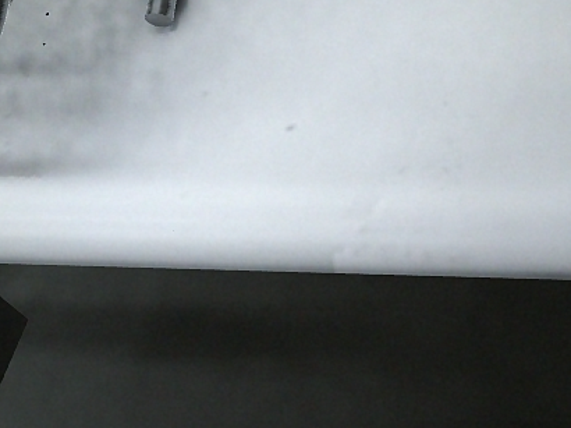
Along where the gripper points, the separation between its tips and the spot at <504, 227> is 10.4 centimeters.
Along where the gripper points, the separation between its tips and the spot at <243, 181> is 12.7 centimeters.
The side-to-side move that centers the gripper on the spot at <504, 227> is 6.2 centimeters to the right.
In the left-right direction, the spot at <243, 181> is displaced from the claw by 1.2 centimeters to the left.
